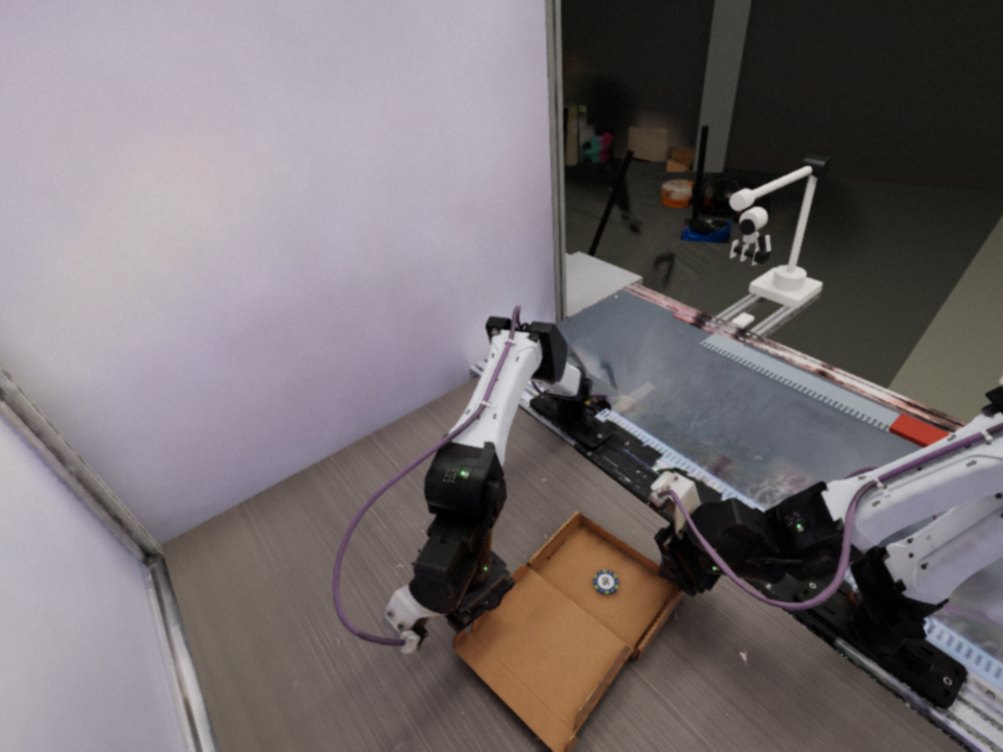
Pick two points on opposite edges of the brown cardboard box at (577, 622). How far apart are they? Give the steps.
Physical span ≈ 29.8 cm
Opposite edges: (504, 702), (641, 554)
Apparent span = √((641 - 504)² + (702 - 554)²) = 202 px
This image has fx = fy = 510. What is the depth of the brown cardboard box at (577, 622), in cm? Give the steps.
Distance from the camera = focal length × physical span / apparent span = 510 × 29.8 / 202 = 75.2 cm
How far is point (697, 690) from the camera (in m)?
0.679
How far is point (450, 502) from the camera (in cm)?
55.4
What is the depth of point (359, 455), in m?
1.059
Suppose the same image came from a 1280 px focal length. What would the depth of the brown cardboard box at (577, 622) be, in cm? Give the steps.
Distance from the camera = focal length × physical span / apparent span = 1280 × 29.8 / 202 = 188.8 cm
